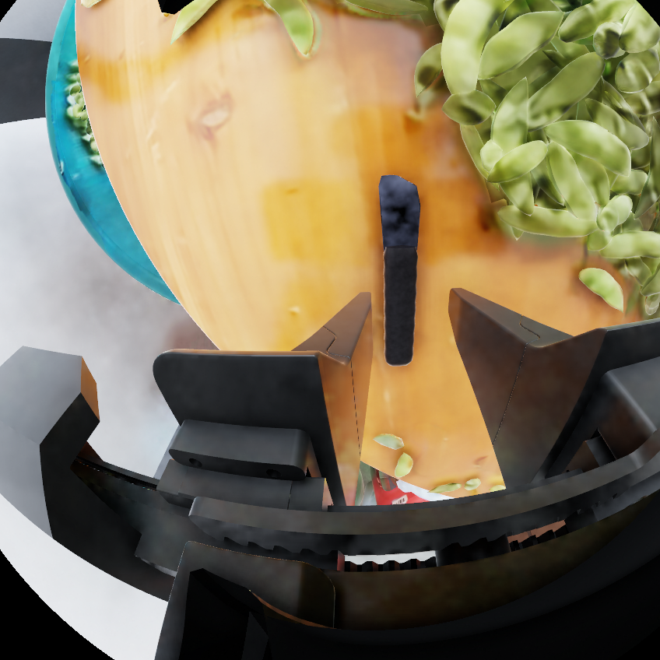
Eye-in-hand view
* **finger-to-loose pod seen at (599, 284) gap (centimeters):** 10.3
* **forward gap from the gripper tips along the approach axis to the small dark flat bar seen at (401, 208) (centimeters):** 1.6
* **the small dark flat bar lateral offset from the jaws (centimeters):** 0.3 to the left
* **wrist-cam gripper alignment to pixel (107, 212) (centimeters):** 23.2 to the left and 2.8 up
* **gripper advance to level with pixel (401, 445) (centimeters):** 2.4
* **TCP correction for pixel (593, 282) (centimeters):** 9.8 to the right and 0.2 up
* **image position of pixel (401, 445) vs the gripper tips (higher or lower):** lower
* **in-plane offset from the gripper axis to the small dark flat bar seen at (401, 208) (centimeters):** 0.3 to the left and 3.2 up
